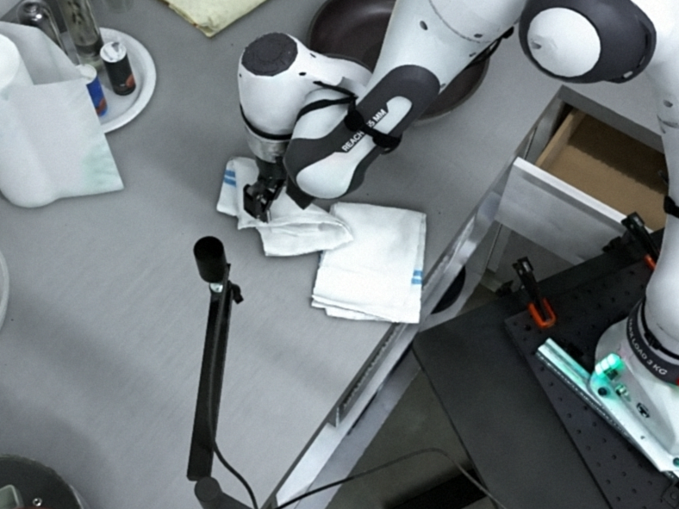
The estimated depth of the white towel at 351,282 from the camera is 1.37 m.
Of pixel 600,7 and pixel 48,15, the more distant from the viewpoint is pixel 48,15.
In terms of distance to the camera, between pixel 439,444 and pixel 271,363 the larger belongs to pixel 439,444.
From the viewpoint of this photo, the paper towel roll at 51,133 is 1.30 m away.
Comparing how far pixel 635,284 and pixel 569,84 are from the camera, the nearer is pixel 635,284.
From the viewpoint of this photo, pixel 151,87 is 1.53 m away.
